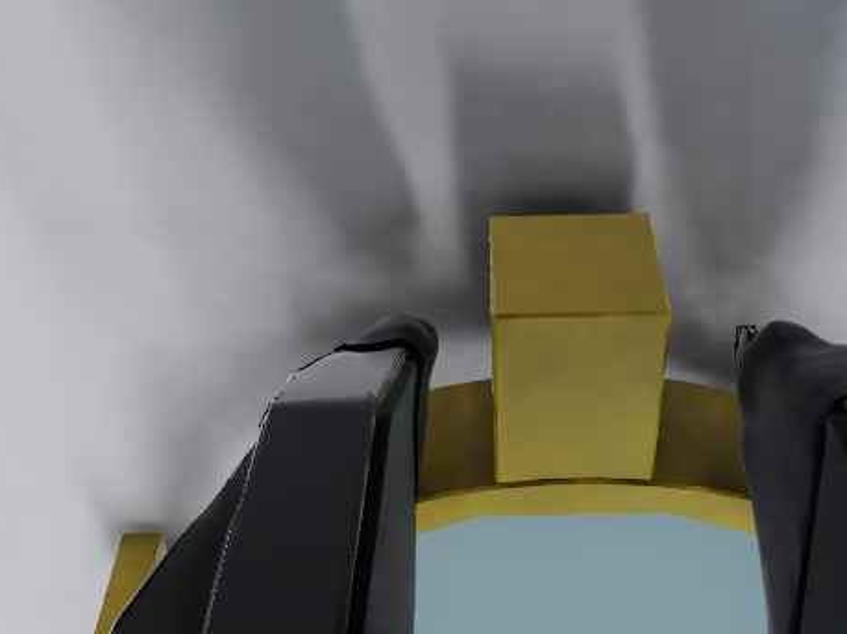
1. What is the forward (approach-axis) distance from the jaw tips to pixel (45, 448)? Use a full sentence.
To be level with pixel (45, 448), the gripper must still advance 2.2 centimetres.
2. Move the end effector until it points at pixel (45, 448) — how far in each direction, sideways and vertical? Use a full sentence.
You point straight at pixel (45, 448) after moving 6.0 centimetres left and 2.7 centimetres down.
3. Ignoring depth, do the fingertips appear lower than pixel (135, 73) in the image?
Yes.
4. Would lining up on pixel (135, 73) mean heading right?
no
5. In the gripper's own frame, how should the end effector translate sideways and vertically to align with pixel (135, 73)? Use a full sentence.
It's 3.9 centimetres left and 2.3 centimetres up in the gripper's frame.
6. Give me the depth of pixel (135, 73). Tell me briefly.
The camera depth at pixel (135, 73) is 10.2 centimetres.
